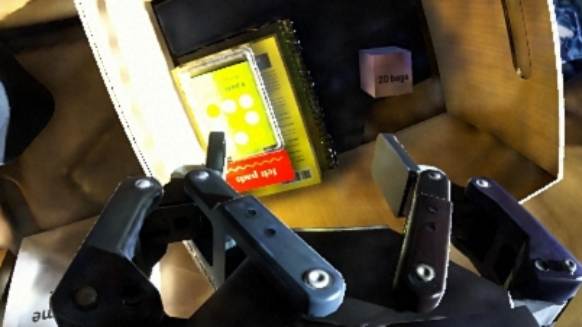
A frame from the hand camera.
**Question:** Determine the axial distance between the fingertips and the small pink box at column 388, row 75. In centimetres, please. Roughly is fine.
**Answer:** 27 centimeters.

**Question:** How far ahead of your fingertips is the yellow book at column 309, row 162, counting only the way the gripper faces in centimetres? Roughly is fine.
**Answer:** 27 centimeters.

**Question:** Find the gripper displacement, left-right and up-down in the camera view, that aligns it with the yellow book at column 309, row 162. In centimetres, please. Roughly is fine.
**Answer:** Right: 6 centimeters and down: 16 centimeters.

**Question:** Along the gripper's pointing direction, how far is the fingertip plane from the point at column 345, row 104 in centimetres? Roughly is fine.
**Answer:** 32 centimeters.

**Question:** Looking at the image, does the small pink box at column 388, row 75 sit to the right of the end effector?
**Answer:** Yes.

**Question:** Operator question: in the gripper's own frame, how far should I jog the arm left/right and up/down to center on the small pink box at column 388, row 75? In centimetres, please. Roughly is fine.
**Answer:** Right: 16 centimeters and down: 4 centimeters.

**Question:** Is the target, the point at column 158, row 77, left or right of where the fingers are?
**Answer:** Left.

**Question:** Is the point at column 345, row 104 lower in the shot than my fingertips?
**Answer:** No.

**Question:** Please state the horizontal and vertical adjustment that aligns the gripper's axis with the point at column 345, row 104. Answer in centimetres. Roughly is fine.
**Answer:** Right: 12 centimeters and down: 10 centimeters.

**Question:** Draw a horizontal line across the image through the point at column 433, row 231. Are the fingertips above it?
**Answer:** Yes.

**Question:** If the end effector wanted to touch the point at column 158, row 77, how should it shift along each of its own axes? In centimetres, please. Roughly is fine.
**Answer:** Left: 12 centimeters, down: 4 centimeters and forward: 24 centimeters.

